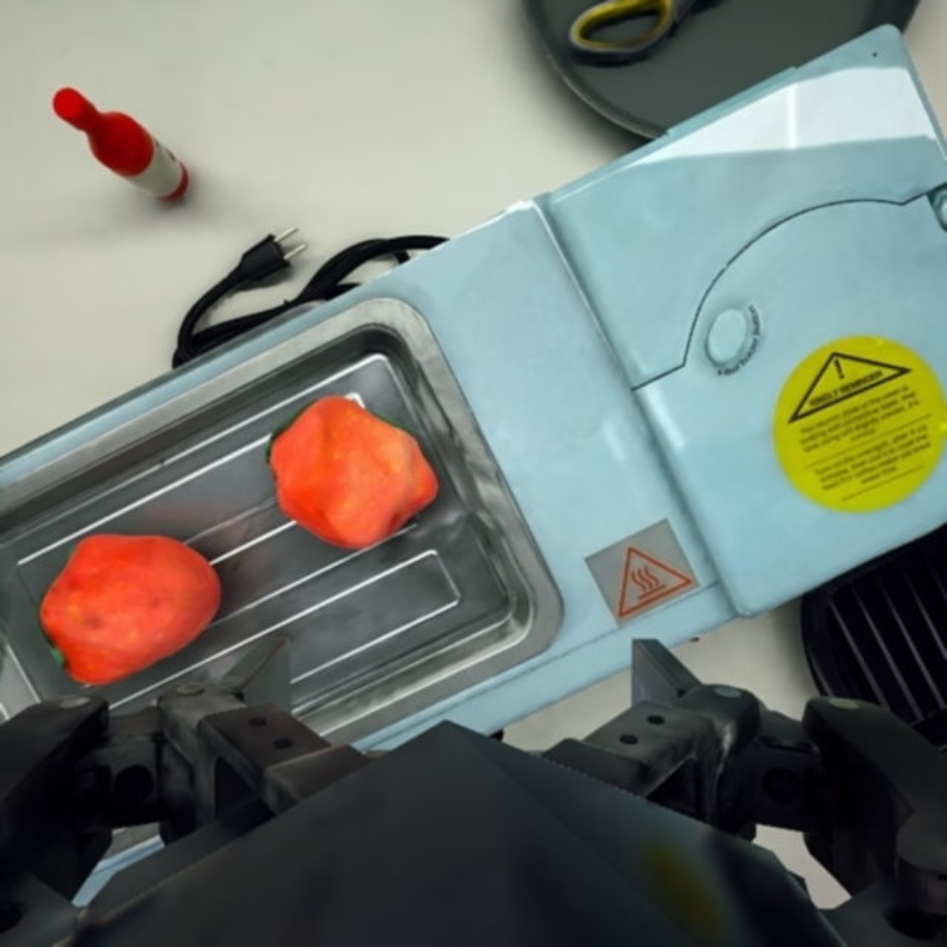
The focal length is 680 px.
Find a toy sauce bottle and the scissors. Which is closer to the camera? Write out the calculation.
Toy sauce bottle: at (105, 142), depth ≈ 37.2 cm
Scissors: at (616, 52), depth ≈ 42.3 cm
Compare the depths: 37.2 < 42.3
Answer: toy sauce bottle
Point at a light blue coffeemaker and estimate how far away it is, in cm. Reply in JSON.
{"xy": [688, 330], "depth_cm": 24.6}
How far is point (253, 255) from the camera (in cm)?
43.9
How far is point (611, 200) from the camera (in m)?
0.243
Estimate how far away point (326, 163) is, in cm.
44.9
